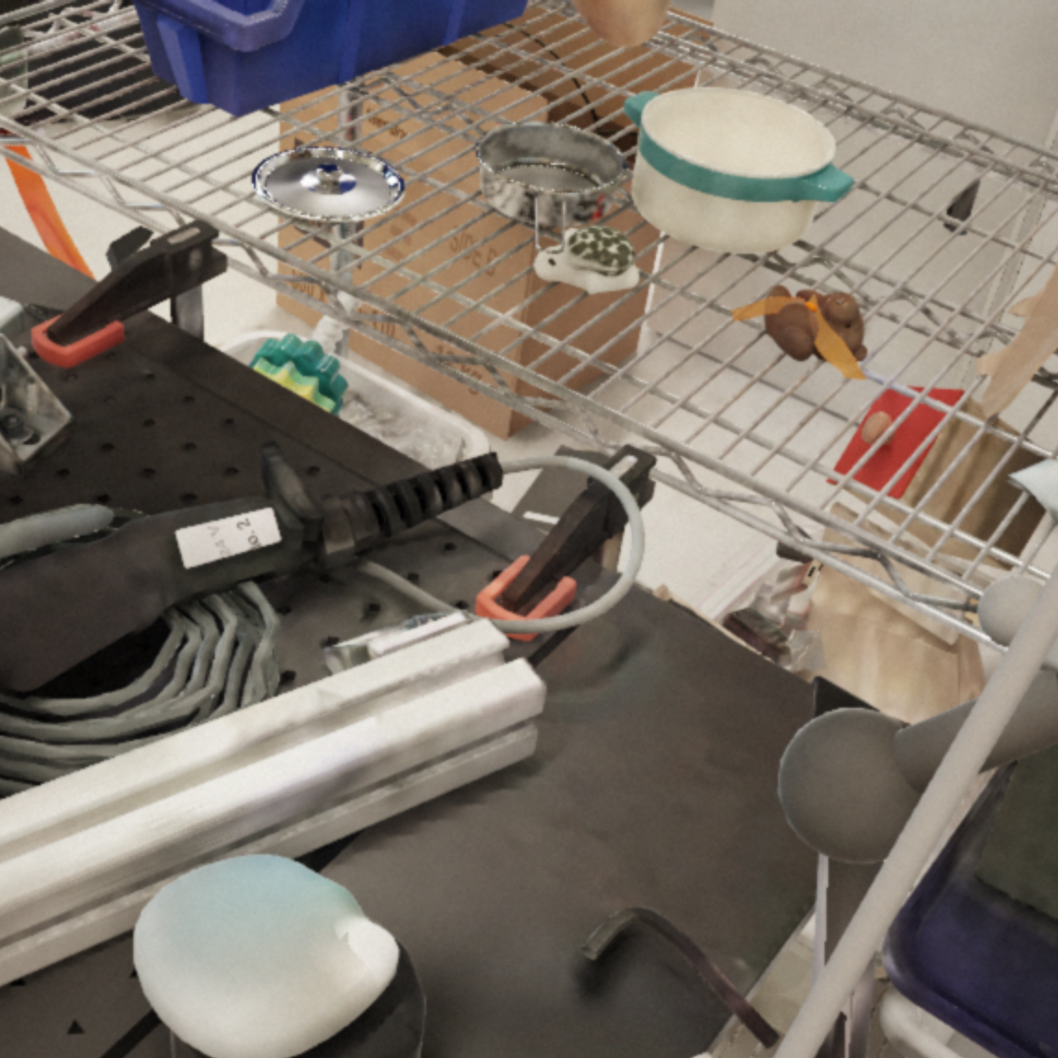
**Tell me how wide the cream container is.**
Around 131 millimetres across.

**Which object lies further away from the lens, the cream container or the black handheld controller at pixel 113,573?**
My answer is the cream container.

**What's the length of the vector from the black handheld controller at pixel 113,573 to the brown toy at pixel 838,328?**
They're about 488 millimetres apart.

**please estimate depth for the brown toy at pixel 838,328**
About 873 millimetres.

